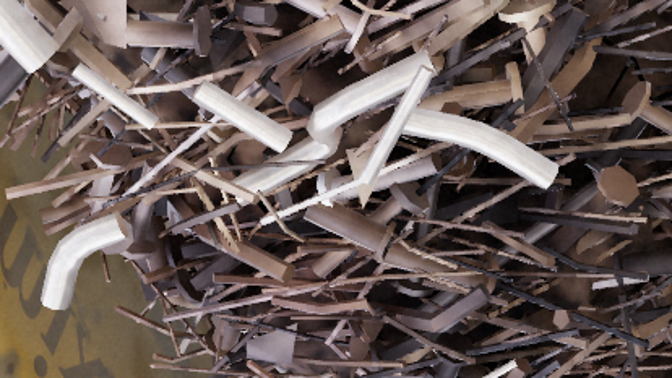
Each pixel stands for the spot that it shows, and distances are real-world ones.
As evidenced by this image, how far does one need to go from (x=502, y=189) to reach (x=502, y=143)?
0.022 meters

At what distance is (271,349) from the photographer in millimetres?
197

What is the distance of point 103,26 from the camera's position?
0.566ft

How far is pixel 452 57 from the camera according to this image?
176 mm

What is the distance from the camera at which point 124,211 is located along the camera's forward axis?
7.42 inches

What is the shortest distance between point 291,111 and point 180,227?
1.8 cm

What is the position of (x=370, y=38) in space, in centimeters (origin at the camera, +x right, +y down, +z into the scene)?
(0.4, -1.5, 17.9)

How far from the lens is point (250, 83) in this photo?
0.574 feet

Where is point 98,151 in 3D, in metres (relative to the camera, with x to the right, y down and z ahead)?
(-0.025, -0.004, 0.186)

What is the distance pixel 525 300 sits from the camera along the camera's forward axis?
7.34 inches

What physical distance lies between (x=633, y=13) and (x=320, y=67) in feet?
0.105

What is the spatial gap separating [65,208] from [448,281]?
0.149 ft

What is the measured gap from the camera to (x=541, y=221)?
0.601 feet

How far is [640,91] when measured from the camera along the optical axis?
0.177m

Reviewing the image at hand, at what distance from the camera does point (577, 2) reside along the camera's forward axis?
17.3cm

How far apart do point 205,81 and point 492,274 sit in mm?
36

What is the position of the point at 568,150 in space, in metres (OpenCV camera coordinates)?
(0.024, -0.004, 0.180)

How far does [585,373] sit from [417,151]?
37 mm
